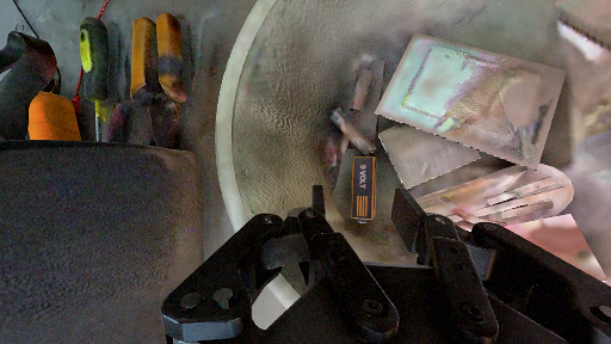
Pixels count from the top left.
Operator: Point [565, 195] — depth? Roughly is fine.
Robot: 16 centimeters
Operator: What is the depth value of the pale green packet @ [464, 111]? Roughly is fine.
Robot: 18 centimeters
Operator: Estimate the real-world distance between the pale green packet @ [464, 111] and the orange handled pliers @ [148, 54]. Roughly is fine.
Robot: 29 centimeters
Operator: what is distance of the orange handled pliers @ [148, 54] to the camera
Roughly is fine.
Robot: 27 centimeters
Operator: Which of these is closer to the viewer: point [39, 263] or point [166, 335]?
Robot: point [166, 335]
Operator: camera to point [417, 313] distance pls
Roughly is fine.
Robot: 7 centimeters
